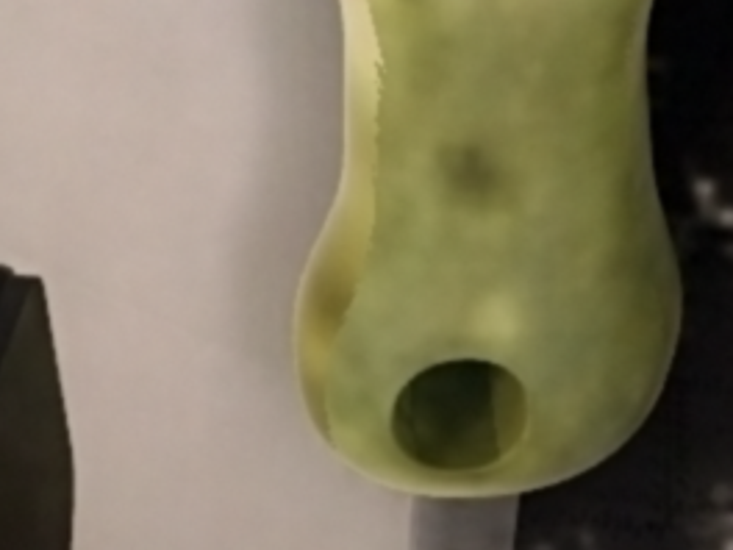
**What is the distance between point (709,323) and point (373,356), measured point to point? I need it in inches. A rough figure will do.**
about 1 inch

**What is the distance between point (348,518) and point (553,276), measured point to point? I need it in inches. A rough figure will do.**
about 2 inches

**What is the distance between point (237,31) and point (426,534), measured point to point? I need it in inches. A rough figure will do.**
about 2 inches

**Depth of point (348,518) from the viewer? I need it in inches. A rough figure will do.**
about 6 inches

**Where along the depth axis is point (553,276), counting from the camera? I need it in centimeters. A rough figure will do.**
about 12 centimeters

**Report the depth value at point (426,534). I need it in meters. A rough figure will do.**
about 0.16 meters

